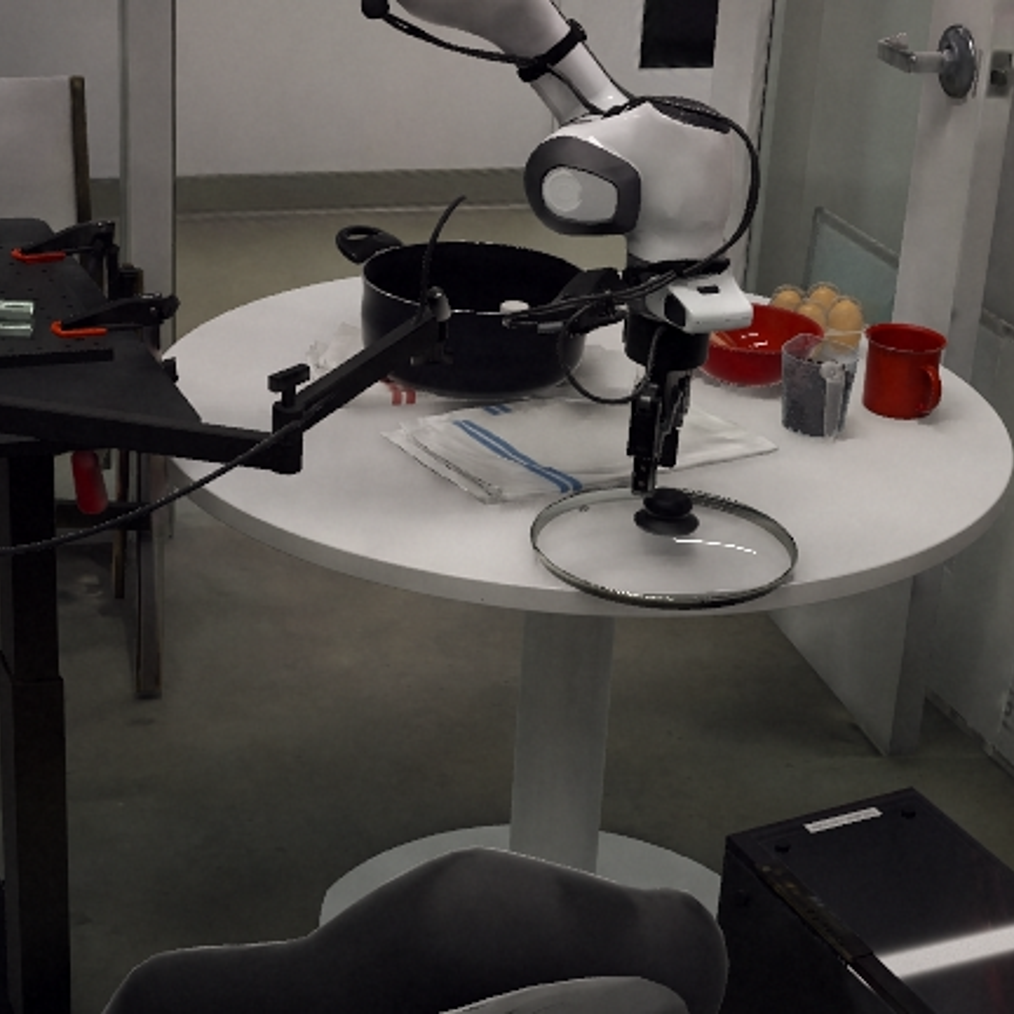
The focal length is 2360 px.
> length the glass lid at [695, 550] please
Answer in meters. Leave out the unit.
0.24
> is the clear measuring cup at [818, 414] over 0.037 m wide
yes
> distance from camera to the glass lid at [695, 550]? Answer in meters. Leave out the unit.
2.10
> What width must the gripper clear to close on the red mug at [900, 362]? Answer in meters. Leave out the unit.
0.08
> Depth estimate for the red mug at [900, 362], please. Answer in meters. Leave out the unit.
2.50
